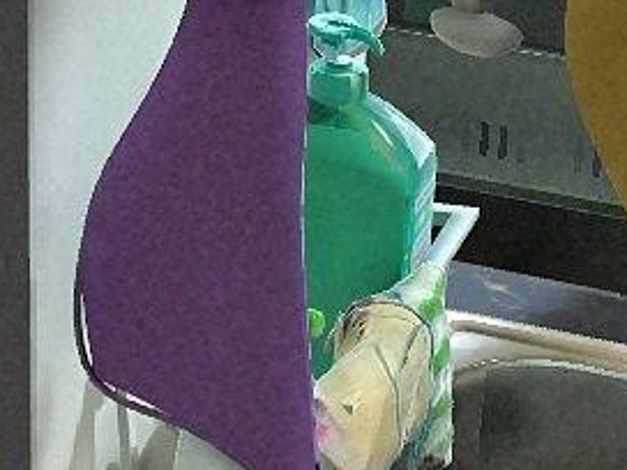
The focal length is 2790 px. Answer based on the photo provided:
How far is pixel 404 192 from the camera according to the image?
186.8cm

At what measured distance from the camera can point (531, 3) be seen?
3.446 m

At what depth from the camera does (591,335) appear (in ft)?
6.890

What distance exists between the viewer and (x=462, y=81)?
124.08 inches

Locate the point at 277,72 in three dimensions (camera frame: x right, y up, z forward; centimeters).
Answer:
(-2.0, 9.0, 155.4)

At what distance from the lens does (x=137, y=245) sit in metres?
1.633

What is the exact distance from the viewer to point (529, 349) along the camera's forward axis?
2.074m

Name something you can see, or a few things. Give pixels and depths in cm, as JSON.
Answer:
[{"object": "beige cloth", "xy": [393, 415], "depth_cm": 176.4}]

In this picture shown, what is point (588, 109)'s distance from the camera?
1524 mm

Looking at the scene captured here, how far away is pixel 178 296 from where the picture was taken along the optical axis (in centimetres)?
163.9

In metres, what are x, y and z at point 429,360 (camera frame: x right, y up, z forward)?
(0.076, -0.082, 1.827)
